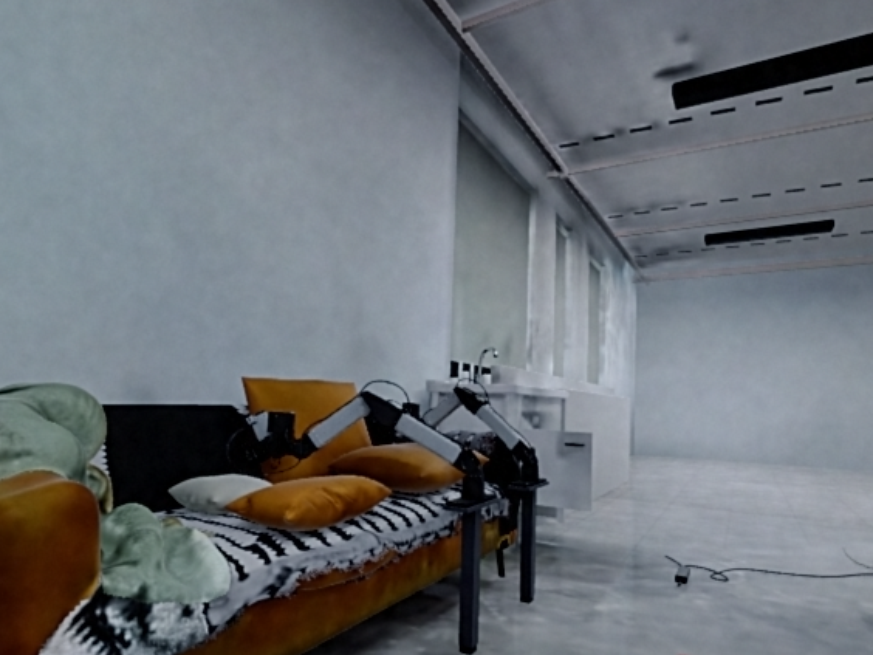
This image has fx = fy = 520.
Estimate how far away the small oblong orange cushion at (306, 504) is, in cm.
128.5
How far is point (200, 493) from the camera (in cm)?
128.5
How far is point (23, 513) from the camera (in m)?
0.691
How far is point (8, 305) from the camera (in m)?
1.260
